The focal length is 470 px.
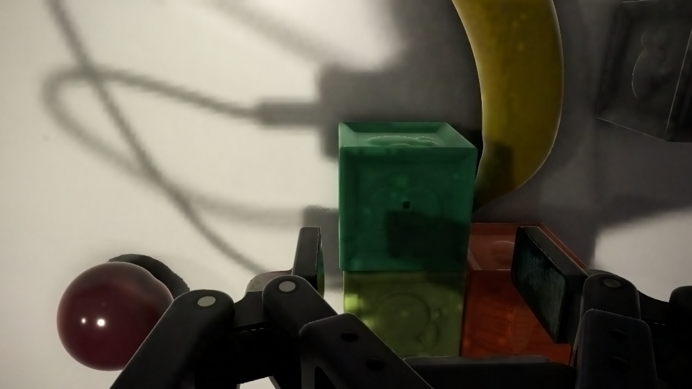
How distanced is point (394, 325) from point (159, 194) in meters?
0.14

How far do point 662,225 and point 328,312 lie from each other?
23.2cm

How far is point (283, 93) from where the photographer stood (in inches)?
8.92

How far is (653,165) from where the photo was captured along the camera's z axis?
24.4 cm

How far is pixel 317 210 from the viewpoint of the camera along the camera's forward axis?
247 mm

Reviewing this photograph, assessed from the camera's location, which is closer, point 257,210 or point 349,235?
point 349,235

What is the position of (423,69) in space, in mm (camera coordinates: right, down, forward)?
(37, -59, 224)

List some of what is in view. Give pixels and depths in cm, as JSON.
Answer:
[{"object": "yellow banana", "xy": [510, 131], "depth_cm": 20.3}, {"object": "green building block", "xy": [428, 168], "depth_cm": 18.8}]

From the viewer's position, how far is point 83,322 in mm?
212

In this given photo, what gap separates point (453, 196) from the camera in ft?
0.63

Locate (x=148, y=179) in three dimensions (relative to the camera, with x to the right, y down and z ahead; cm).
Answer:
(-10.0, -0.7, 23.9)

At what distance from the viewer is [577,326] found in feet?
0.41

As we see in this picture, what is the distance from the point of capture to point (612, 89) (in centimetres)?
22.4

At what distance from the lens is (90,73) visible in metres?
0.22

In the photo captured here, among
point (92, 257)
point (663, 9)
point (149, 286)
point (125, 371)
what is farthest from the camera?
point (92, 257)

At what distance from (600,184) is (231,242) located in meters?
0.20

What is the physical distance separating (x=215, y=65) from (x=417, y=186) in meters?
0.11

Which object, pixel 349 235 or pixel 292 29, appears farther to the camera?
pixel 292 29
